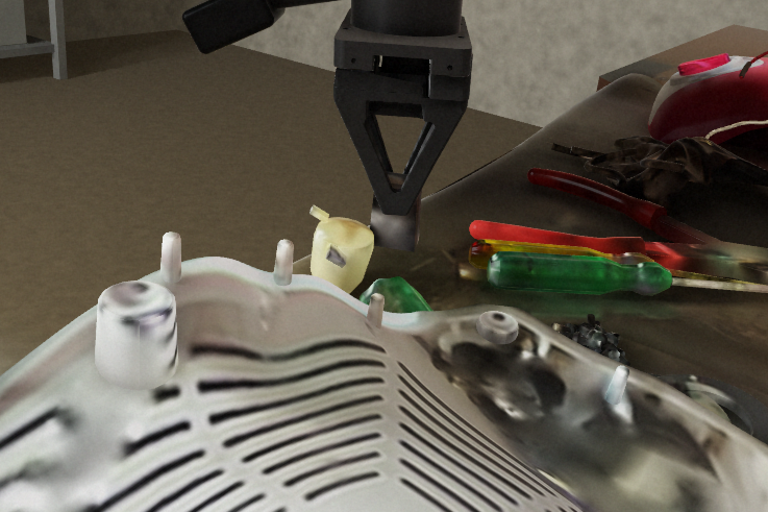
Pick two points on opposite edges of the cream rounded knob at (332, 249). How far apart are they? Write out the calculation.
Physical size ~ 3.0 cm
Edge pixels: (312, 242), (368, 262)
Size in the image = sqrt((368 - 312)**2 + (262 - 242)**2) = 59 px
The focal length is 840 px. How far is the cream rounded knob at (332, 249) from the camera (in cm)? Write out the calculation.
Distance from the camera = focal length * physical size / size in the image = 840 * 3.0 / 59 = 42.7 cm
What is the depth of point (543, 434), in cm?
28.8
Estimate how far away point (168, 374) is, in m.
0.210
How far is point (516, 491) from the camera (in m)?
0.224
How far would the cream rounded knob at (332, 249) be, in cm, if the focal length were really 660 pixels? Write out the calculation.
Distance from the camera = focal length * physical size / size in the image = 660 * 3.0 / 59 = 33.6 cm
